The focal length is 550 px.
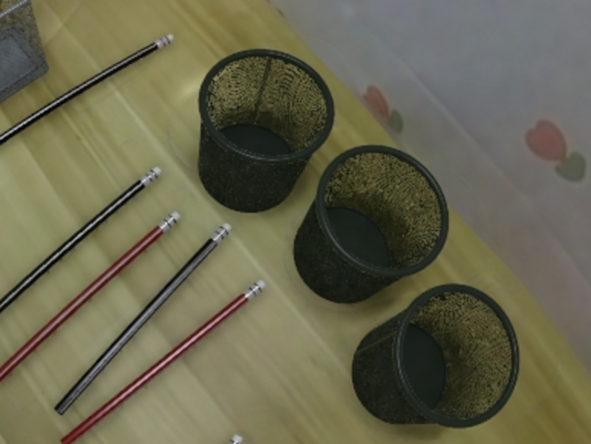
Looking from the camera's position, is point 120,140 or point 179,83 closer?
point 120,140

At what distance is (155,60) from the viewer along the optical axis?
17.70 inches

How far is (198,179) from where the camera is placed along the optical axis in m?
0.42

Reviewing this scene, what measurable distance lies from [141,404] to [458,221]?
0.29 metres

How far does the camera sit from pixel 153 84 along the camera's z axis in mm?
440

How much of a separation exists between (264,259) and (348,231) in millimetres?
71

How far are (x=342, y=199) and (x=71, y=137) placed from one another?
0.731 feet

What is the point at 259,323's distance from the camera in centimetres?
38.8

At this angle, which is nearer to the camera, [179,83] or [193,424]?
[193,424]

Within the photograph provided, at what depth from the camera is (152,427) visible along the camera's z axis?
34.6 centimetres

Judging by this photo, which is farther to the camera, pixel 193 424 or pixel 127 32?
pixel 127 32

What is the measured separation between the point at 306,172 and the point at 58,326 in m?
0.23

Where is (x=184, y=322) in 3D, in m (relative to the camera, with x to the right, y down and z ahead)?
(-0.078, 0.071, 0.377)

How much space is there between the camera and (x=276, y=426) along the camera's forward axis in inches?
14.34

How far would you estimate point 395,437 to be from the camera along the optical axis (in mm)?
379

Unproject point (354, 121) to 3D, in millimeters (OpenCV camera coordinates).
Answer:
(51, -87, 468)

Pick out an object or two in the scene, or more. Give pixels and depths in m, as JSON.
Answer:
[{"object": "red pencil", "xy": [80, 299], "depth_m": 0.359}, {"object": "black round mesh holder", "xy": [256, 146], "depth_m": 0.437}]

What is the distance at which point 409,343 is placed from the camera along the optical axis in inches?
15.96
